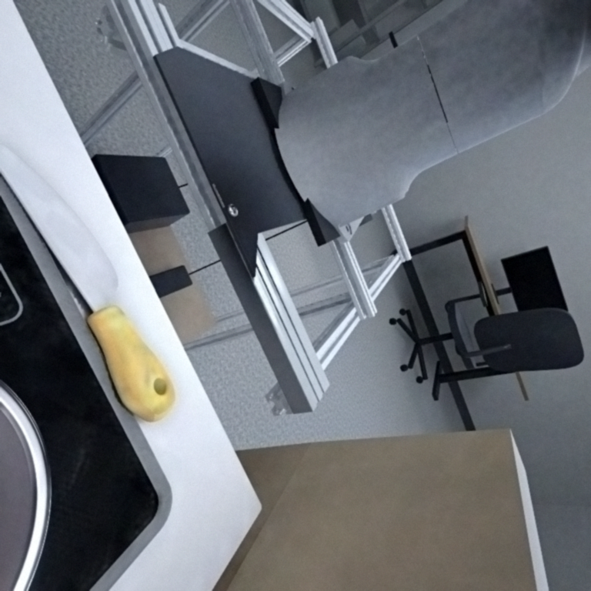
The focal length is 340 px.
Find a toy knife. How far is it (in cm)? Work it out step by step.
Location: (144, 375)
Edge pixels: (26, 163), (162, 418)
Span in pixels = √((162 − 26)² + (418 − 163)²) = 289 px
Actual span ≈ 12.5 cm
Distance from the camera = focal length × actual span ÷ span in pixels = 340 × 12.5 ÷ 289 = 14.7 cm
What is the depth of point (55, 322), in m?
0.138
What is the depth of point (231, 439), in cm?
107.2
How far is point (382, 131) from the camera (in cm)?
29.9
